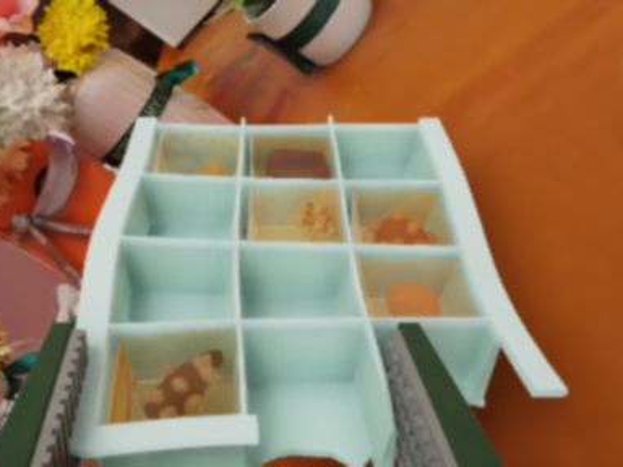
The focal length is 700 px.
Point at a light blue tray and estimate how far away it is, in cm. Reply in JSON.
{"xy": [320, 333], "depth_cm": 17.2}
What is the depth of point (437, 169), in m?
0.230
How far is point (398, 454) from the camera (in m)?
0.147
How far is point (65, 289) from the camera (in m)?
0.500
